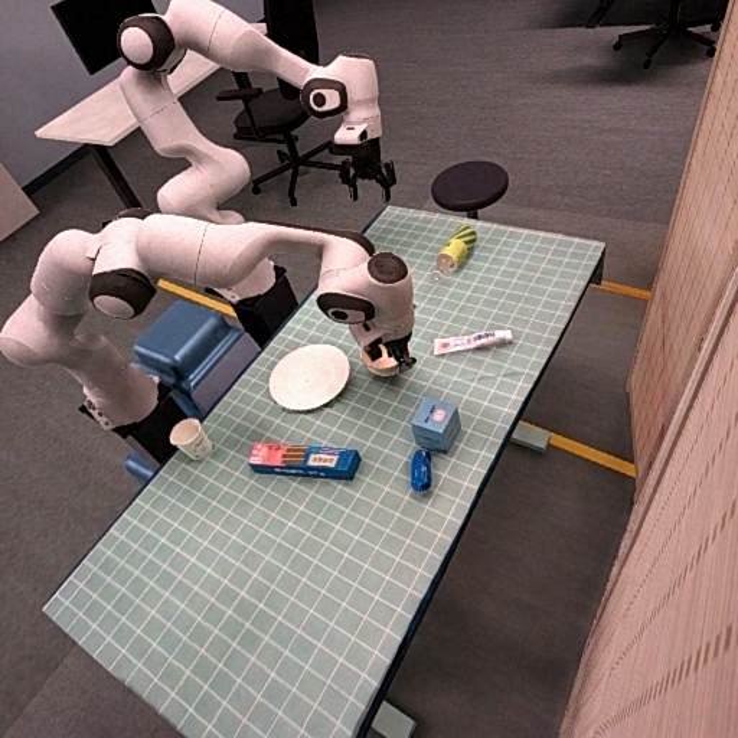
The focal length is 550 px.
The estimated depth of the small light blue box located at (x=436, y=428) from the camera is 1.09 metres.
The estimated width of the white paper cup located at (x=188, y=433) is 0.07 metres.
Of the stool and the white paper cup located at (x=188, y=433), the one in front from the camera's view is the white paper cup.
